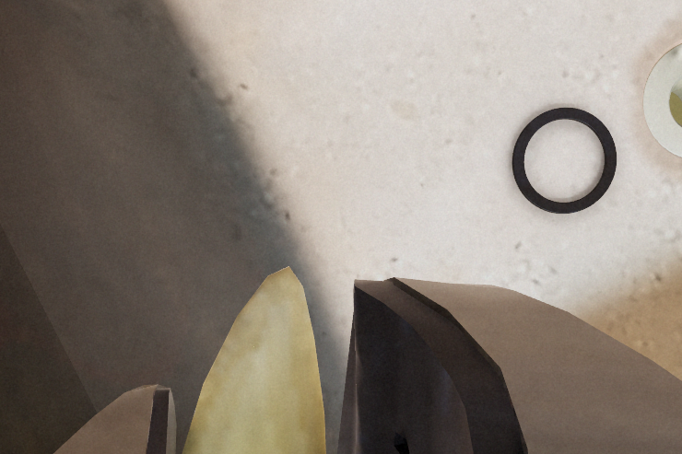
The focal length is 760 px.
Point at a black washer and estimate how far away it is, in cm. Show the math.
Pixel: (526, 185)
Endpoints: (564, 107), (564, 213)
Apparent size = 213 − 107 = 106 px
Physical size ≈ 4.9 cm
Depth = focal length × physical size / apparent size = 760 × 4.9 / 106 = 35.1 cm
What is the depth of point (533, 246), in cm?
36.4
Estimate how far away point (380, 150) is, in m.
0.355
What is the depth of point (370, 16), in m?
0.343
